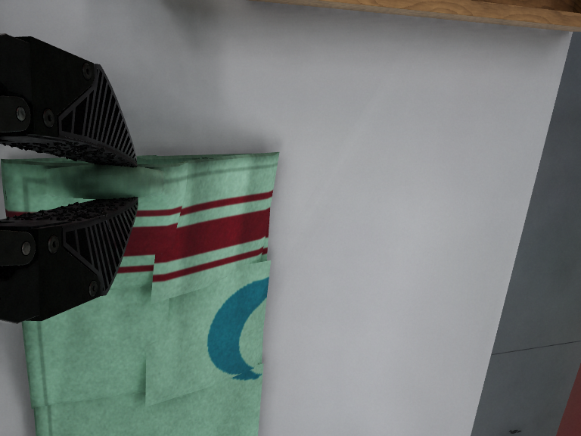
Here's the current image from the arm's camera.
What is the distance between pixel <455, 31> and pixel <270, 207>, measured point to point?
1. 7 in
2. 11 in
1. 7 in
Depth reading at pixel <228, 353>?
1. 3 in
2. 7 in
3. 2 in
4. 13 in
4. 13 in
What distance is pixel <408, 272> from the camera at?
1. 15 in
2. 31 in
1. 15 in
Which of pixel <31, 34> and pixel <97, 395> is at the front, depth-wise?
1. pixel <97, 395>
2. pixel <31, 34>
2. pixel <31, 34>
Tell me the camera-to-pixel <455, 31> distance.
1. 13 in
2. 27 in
1. 13 in
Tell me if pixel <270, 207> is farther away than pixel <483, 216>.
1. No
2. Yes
1. No
